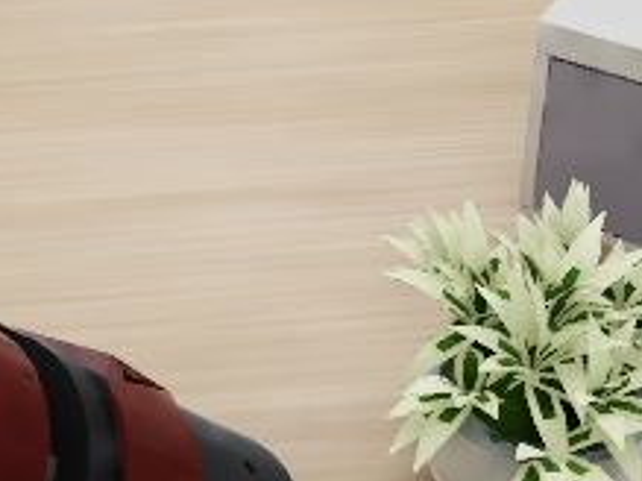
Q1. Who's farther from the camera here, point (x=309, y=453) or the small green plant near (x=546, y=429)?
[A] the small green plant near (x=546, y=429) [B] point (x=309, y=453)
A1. [B] point (x=309, y=453)

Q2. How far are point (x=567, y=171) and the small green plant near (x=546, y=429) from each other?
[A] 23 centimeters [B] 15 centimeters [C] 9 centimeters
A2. [B] 15 centimeters

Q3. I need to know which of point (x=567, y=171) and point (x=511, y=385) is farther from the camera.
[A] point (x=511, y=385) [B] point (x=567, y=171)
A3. [B] point (x=567, y=171)

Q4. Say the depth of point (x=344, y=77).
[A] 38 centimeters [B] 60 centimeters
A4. [B] 60 centimeters

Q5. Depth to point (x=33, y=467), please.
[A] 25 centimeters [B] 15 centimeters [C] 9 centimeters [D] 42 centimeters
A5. [A] 25 centimeters

